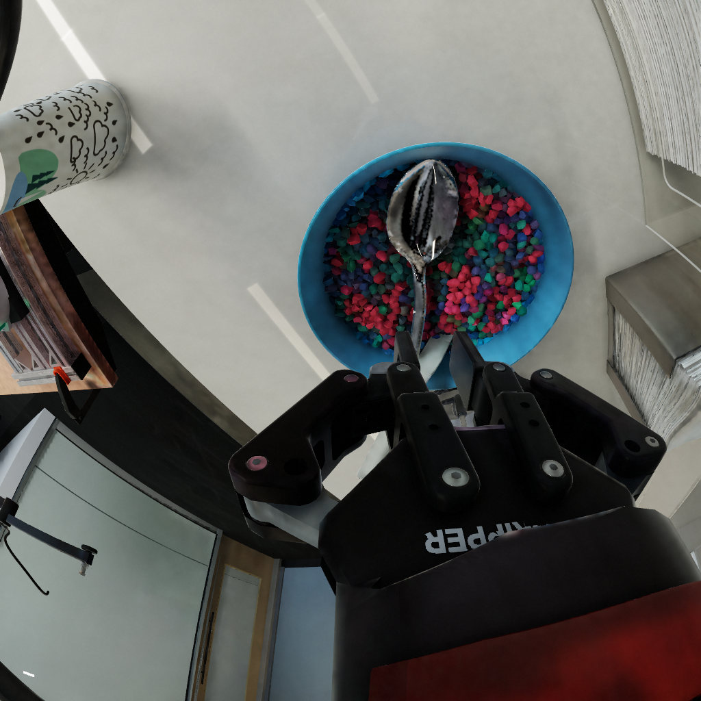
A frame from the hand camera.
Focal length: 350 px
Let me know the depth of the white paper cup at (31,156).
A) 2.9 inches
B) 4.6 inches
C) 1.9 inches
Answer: B
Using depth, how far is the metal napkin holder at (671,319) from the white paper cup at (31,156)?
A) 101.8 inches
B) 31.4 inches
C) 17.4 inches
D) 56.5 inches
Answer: C
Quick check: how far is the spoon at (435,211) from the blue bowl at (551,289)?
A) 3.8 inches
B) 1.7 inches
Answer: A
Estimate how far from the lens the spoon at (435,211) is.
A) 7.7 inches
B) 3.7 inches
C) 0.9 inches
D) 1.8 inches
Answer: A
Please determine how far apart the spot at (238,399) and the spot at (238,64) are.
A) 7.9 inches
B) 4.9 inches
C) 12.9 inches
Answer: C
